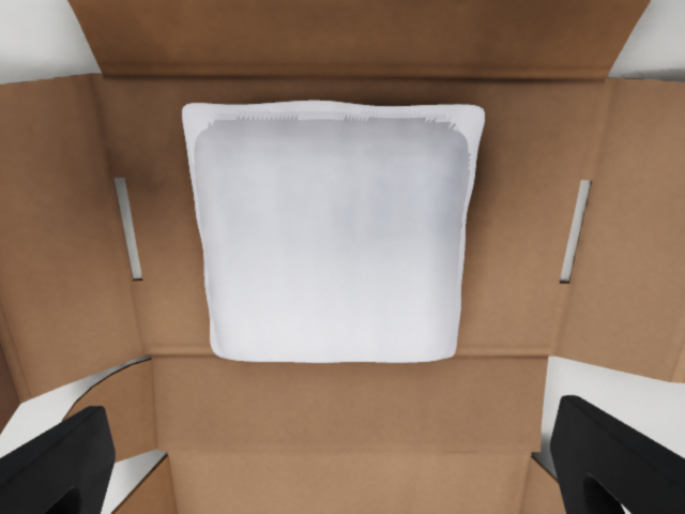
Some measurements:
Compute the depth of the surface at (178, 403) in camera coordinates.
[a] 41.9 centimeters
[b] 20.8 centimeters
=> [b] 20.8 centimeters
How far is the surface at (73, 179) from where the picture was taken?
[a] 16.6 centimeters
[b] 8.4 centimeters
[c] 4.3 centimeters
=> [a] 16.6 centimeters
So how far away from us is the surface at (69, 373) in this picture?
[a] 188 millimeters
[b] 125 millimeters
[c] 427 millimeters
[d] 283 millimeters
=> [a] 188 millimeters
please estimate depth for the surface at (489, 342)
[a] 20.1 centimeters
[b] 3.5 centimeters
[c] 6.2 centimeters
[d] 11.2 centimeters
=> [a] 20.1 centimeters
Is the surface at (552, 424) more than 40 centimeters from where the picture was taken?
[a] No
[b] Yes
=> [a] No
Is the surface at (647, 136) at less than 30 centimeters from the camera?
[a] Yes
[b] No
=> [a] Yes
